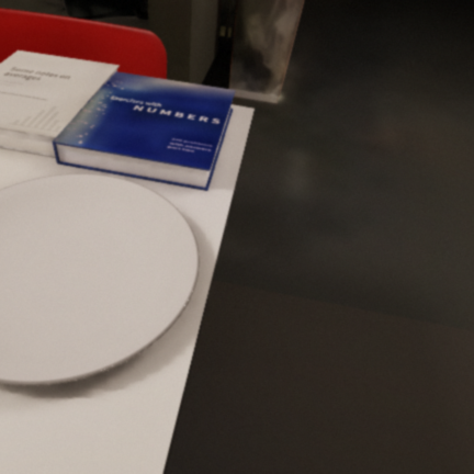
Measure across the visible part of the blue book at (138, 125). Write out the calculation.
Actual size ≈ 21.9 cm
Edge pixels: (76, 114), (223, 141)
Size in pixels = √((223 - 76)² + (141 - 114)²) = 149 px
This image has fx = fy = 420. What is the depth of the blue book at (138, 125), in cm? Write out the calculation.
Distance = focal length × actual size / size in pixels = 420 × 21.9 / 149 = 61.7 cm
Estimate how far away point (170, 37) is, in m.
1.641
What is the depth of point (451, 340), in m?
1.332
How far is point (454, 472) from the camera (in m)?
1.055
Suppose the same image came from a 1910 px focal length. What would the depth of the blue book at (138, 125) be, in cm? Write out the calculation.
Distance = focal length × actual size / size in pixels = 1910 × 21.9 / 149 = 280.7 cm
